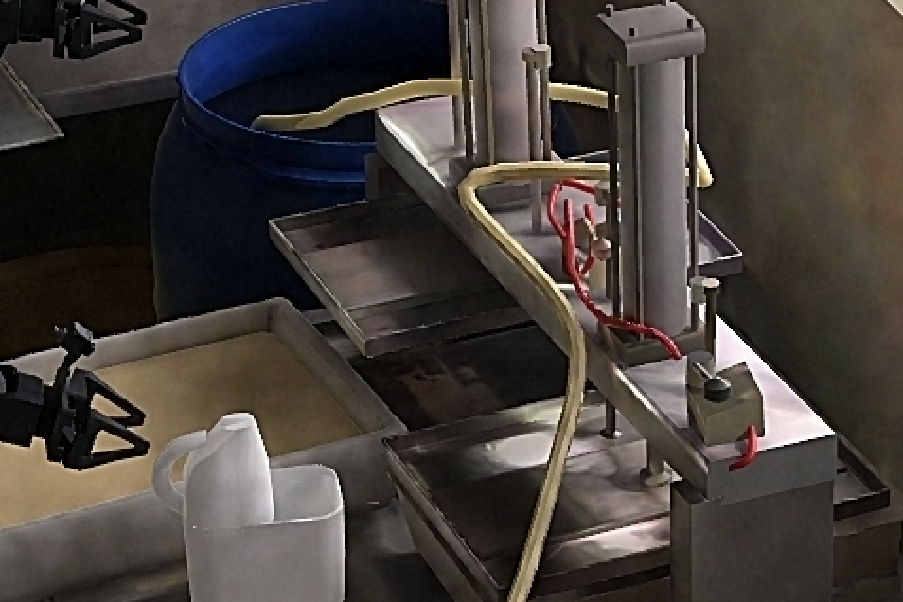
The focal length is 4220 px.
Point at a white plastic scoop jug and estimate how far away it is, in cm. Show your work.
Pixel: (254, 572)
Edge pixels: (185, 548), (342, 498)
Span in the image = √((342 − 185)² + (548 − 498)²) = 165 px
Physical span ≈ 18.0 cm
Depth = focal length × physical span ÷ span in the image = 4220 × 18.0 ÷ 165 = 460.4 cm
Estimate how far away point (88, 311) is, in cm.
626.6
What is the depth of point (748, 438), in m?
4.366
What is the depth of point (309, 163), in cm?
529.2
